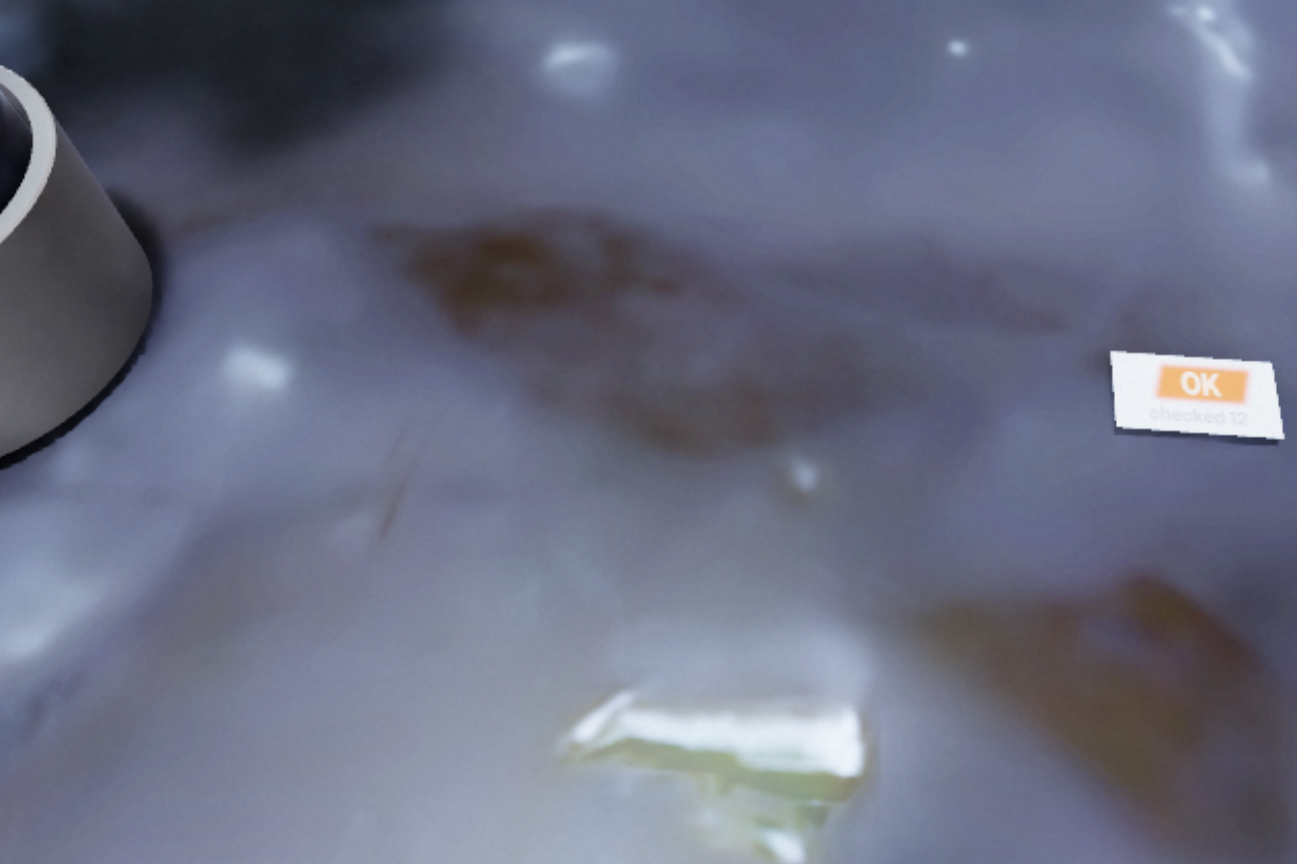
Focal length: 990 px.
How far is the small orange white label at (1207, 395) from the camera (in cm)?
23.5
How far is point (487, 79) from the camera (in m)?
0.291
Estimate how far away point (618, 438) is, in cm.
22.8
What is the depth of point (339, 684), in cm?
19.6
